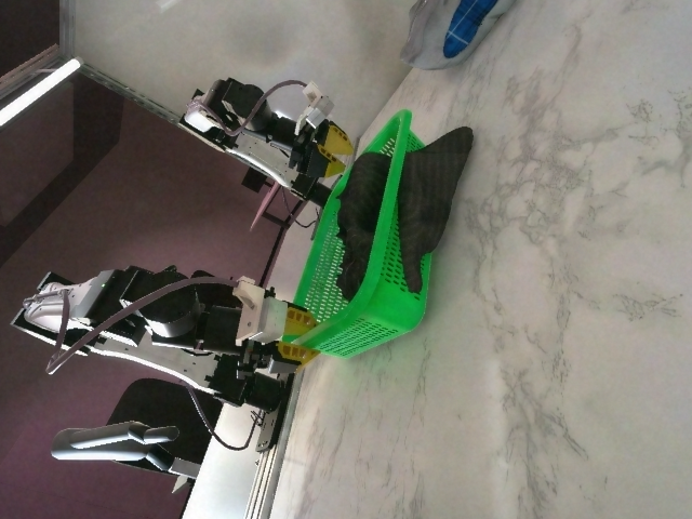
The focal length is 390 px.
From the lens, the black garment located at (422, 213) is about 49.5 cm away.
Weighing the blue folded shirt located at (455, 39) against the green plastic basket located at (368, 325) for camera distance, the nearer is the green plastic basket.
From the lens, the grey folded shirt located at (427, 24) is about 70.7 cm away.
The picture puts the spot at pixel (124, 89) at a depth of 132.5 cm.
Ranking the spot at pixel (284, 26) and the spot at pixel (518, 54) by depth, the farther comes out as the spot at pixel (284, 26).
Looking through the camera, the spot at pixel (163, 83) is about 132.0 cm away.
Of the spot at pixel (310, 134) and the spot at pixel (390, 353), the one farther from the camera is the spot at pixel (310, 134).
